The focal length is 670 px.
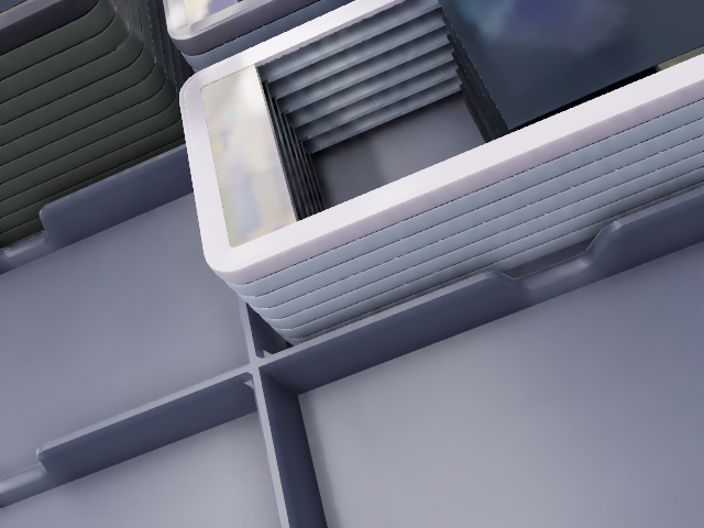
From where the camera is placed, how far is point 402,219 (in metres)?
0.164

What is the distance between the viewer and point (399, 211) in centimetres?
16.1

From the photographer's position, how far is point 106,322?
0.235m

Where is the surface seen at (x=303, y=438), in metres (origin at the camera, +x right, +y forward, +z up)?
(-0.014, 0.189, -0.049)

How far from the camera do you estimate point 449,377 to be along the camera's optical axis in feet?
0.615

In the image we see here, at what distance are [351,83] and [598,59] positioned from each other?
0.267ft

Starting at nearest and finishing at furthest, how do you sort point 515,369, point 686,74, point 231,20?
point 686,74
point 515,369
point 231,20

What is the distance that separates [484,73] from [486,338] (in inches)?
2.86

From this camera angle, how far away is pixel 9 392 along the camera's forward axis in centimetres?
23.3

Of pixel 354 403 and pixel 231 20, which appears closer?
pixel 354 403

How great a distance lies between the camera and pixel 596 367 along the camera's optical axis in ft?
0.579

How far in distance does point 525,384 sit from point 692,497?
4.6 cm

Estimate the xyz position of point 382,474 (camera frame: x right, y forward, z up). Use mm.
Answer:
(8, 180, -57)

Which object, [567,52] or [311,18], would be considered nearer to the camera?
[567,52]

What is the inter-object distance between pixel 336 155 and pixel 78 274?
4.19 inches

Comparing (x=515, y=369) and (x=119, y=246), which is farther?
(x=119, y=246)

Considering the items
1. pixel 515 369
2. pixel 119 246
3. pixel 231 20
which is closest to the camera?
pixel 515 369

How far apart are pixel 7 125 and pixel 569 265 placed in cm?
18.7

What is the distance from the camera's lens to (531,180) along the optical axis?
16.4 cm

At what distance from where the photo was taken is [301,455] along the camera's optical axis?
18.3 centimetres

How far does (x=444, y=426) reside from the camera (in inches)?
7.13

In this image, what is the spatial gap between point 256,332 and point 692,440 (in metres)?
0.117

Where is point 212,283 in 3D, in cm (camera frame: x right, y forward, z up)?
(-4.8, 22.9, -0.7)
